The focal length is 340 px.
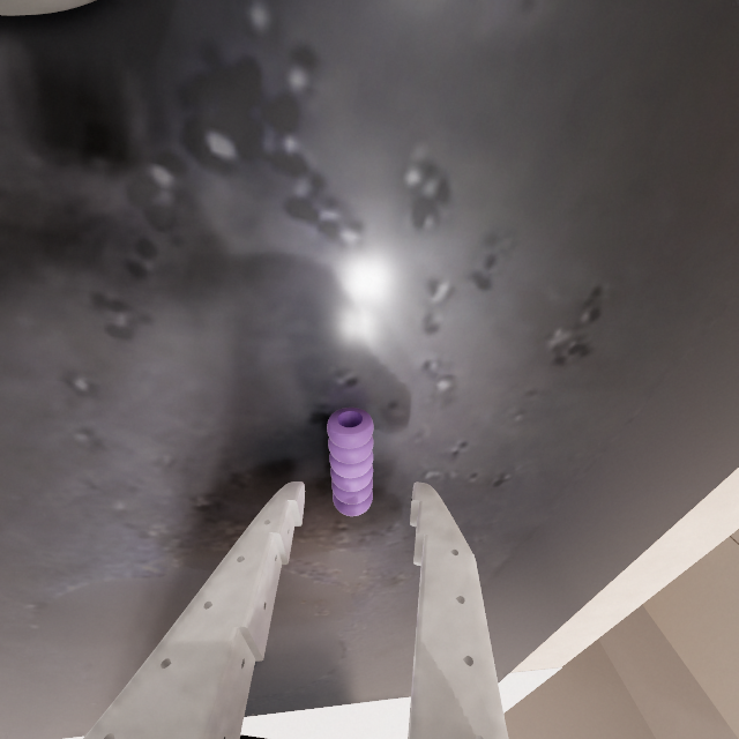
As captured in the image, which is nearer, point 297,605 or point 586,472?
point 586,472

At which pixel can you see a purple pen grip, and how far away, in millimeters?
[358, 484], 107 millimeters

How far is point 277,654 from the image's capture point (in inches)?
7.96

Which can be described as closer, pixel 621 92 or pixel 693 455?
pixel 621 92

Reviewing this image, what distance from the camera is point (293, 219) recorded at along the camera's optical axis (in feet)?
0.250

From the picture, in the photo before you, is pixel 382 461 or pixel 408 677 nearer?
pixel 382 461

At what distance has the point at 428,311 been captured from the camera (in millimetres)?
93

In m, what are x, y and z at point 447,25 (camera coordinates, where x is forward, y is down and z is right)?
(0.062, -0.063, 0.014)

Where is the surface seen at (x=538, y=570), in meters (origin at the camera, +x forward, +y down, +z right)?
(0.188, 0.111, 0.094)

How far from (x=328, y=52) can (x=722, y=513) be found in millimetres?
266

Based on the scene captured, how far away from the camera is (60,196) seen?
0.068 metres

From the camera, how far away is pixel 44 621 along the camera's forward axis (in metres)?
0.150

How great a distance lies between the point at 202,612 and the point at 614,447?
150 mm

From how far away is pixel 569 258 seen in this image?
0.296 feet

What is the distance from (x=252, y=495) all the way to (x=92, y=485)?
0.164ft

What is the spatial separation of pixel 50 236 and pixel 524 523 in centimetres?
19.3

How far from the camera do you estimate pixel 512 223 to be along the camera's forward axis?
8.3cm

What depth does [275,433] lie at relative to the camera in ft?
0.359
